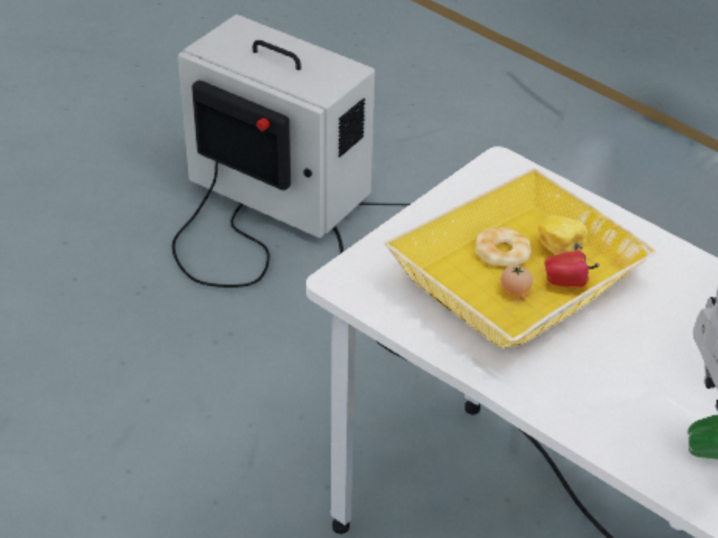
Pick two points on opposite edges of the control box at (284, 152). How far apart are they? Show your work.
True size ≈ 51.9 cm
Opposite edges: (186, 149), (371, 155)
Size in the image = √((371 − 186)² + (155 − 149)²) = 185 px
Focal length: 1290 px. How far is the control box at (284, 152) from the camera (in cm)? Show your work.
Distance = focal length × true size ÷ size in the image = 1290 × 51.9 ÷ 185 = 361.9 cm
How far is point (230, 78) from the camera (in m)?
3.358
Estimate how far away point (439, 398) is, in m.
3.216
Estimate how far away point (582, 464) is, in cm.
213.1
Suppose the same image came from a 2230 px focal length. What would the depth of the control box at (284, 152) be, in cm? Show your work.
Distance = focal length × true size ÷ size in the image = 2230 × 51.9 ÷ 185 = 625.6 cm
